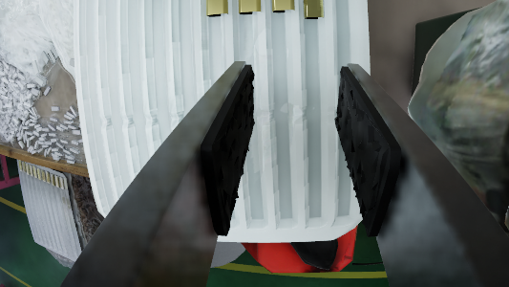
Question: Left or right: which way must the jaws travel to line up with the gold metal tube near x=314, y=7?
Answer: Right

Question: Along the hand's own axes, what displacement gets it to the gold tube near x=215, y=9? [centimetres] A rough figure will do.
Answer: Left: 7 cm / up: 2 cm / forward: 15 cm

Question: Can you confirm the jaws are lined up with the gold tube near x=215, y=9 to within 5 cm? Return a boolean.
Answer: False

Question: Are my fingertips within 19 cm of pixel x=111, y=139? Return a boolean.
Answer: False

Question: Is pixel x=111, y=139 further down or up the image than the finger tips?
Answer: Down

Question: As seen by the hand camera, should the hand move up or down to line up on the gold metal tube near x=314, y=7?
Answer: Up

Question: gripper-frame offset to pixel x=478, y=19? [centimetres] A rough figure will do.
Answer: Right: 15 cm / up: 3 cm / forward: 11 cm

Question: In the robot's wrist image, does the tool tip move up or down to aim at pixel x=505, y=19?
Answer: Up

